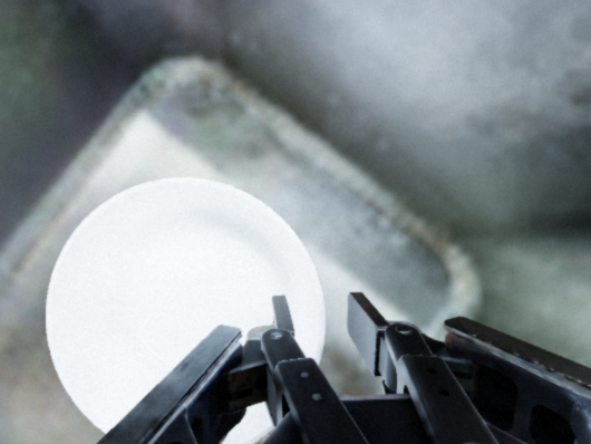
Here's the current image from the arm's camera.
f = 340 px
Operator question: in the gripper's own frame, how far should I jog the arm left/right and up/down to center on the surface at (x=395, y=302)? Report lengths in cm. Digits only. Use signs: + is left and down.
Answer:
-6.4, 1.9
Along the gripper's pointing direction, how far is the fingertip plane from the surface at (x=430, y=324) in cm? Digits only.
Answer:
4.9
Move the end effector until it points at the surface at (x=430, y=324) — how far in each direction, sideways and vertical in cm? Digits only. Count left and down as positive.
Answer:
-8.7, 3.2
